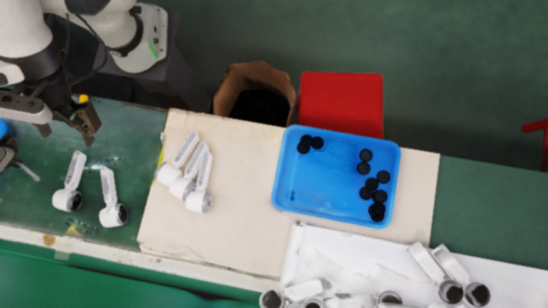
- Estimate how far from the lens the blue tray at 334,168 is.
A: 1.20 meters
B: 0.59 meters
- A
- What is the Euclidean distance between the blue tray at 334,168 and pixel 179,225?
A: 0.22 meters
B: 0.46 meters
C: 0.10 meters
- B
- Pixel 366,164: more than 0.6 meters from the lens or not?
A: Yes
B: No
- A
